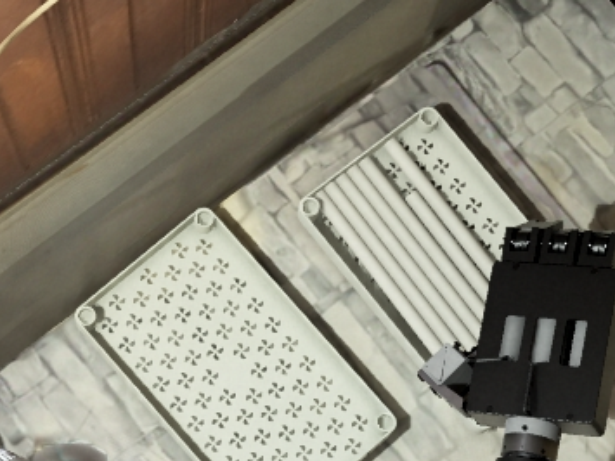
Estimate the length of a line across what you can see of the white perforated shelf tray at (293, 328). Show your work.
True size ≈ 16.3 cm
Opposite edges: (166, 430), (302, 312)
Size in pixels = √((302 − 166)² + (430 − 312)²) = 180 px
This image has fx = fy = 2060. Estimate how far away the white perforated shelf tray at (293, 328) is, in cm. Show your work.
Distance from the camera = focal length × true size / size in pixels = 2060 × 16.3 / 180 = 186.5 cm
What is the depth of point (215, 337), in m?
1.83
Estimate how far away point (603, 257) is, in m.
1.66
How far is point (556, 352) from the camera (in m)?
1.65
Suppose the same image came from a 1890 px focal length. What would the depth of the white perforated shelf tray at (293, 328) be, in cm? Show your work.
Distance from the camera = focal length × true size / size in pixels = 1890 × 16.3 / 180 = 171.2 cm
